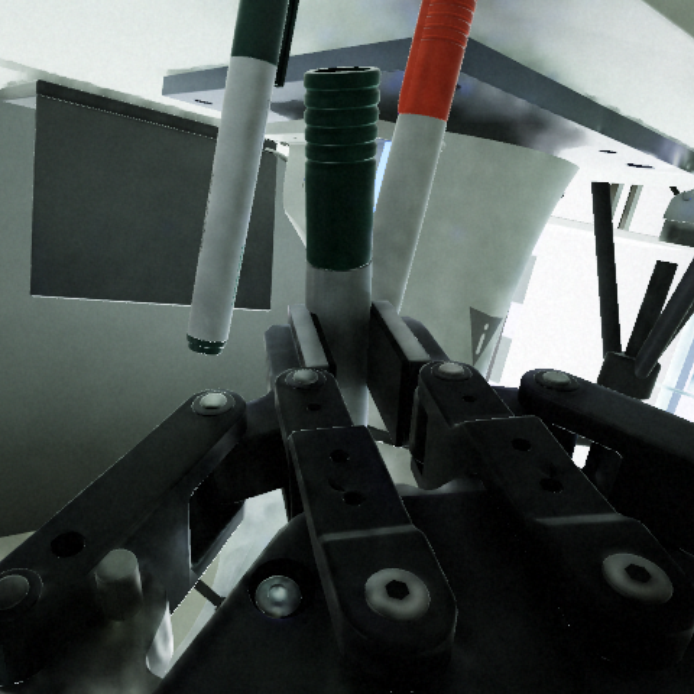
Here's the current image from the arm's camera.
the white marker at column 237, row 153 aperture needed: 17 millimetres
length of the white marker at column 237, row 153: 109 millimetres
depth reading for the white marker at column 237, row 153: 213 millimetres
